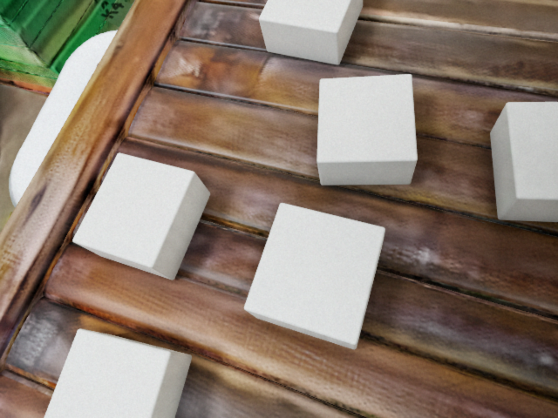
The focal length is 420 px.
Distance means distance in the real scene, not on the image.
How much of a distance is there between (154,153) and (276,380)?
14.0 cm

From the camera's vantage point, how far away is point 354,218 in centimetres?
20.8

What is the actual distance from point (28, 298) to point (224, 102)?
0.149 metres

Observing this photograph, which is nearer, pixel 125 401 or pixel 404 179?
pixel 125 401

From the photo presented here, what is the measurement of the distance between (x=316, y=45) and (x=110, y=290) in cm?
17.1

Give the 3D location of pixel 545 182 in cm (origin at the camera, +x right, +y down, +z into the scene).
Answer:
(10.9, -1.1, 17.2)

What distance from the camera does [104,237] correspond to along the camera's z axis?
0.196 metres

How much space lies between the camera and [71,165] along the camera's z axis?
23.9 cm

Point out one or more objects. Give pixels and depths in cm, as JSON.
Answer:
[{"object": "white block", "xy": [370, 118], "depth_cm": 19.7}]

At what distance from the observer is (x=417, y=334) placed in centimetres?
18.3

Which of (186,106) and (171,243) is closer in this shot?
(171,243)

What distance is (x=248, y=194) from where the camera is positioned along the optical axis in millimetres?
222

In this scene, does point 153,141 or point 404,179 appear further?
point 153,141

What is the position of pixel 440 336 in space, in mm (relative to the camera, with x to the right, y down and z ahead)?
(69, 55, 181)

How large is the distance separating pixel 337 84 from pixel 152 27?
0.136 metres

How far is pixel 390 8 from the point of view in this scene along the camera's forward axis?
0.255m

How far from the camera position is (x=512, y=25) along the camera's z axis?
23.7 centimetres

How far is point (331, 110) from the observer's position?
0.664 feet
